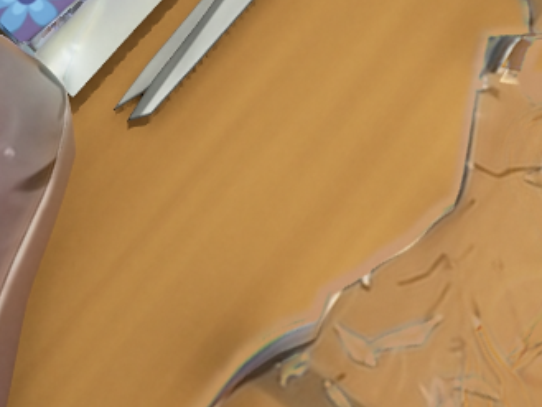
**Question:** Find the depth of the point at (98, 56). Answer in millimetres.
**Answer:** 372 millimetres

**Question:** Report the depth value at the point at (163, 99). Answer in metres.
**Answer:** 0.380 metres

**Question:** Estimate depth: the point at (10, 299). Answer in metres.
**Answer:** 0.319 metres

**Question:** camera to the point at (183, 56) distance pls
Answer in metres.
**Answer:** 0.387 metres

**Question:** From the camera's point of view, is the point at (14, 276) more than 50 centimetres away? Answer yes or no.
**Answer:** No

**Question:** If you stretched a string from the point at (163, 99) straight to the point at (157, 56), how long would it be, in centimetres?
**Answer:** 2.5 centimetres

